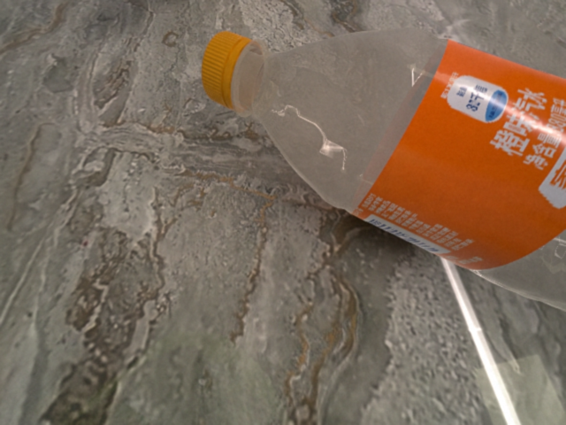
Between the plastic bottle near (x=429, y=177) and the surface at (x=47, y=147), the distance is 8 inches.
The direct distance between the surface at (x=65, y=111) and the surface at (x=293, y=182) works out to 6 inches.
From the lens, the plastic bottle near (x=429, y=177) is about 3 inches away.
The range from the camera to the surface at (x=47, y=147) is 6 inches.
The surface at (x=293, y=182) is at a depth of 5 inches.
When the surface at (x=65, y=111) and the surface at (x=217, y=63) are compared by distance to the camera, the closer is the surface at (x=217, y=63).
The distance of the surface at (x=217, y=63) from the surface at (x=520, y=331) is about 7 inches.
